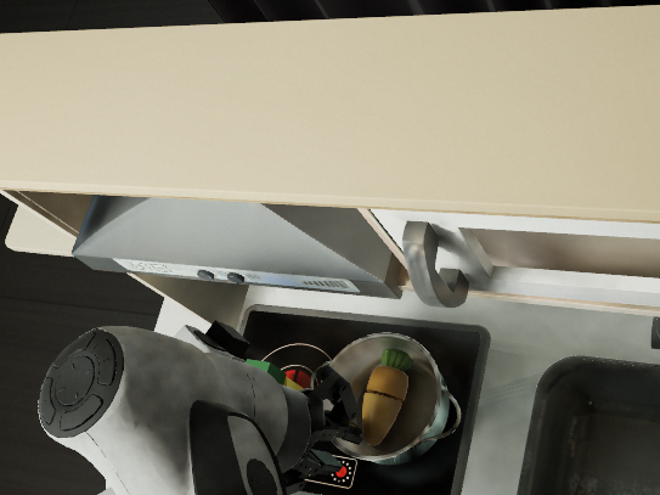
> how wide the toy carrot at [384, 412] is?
Approx. 31 mm
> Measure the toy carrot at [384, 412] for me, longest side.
Approx. 47 mm
